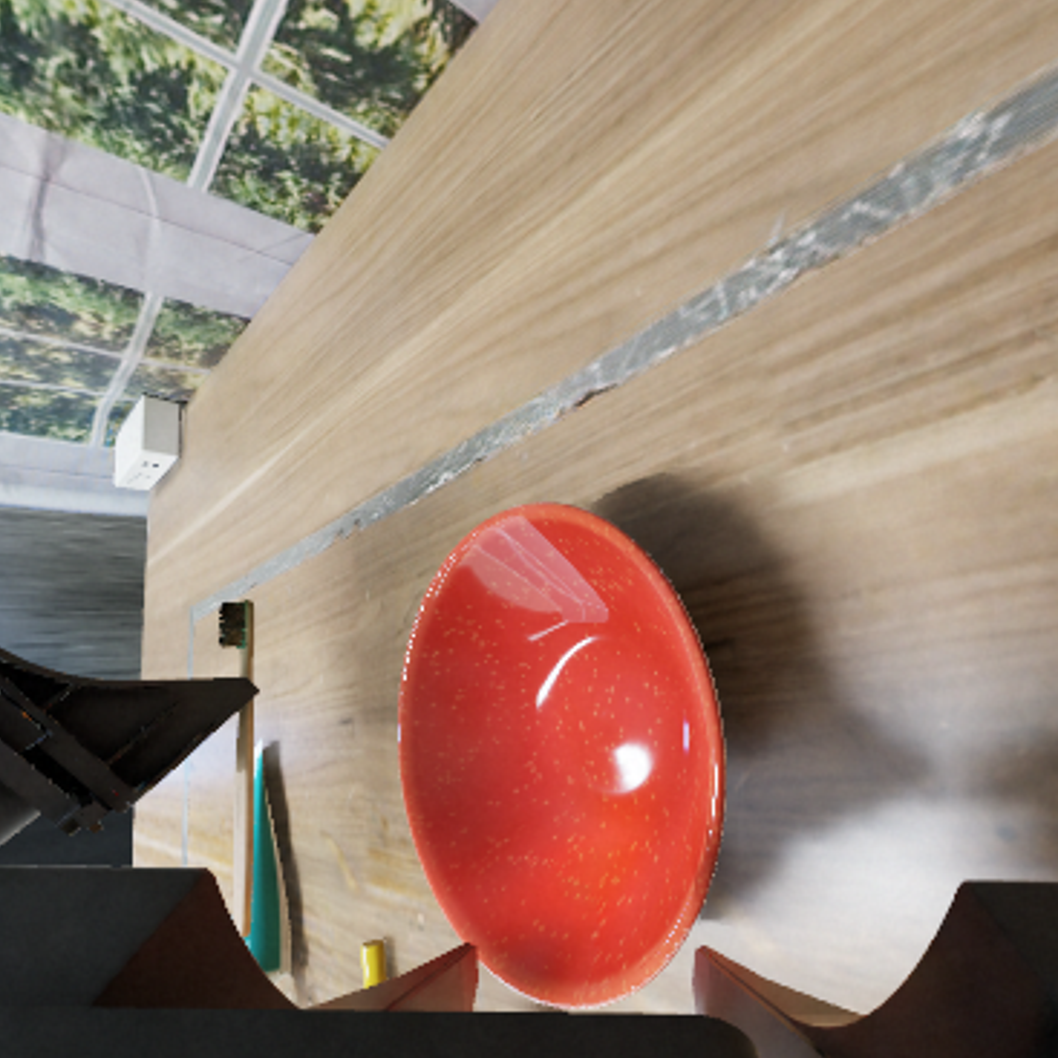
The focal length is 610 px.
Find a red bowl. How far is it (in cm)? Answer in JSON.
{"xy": [497, 707], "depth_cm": 27.5}
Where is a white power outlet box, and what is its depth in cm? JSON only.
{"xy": [159, 442], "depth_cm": 74.0}
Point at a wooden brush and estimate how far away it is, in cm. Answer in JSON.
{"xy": [246, 713], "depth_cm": 36.0}
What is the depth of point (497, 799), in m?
0.263
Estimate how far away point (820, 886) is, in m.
0.194
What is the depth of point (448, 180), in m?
0.381
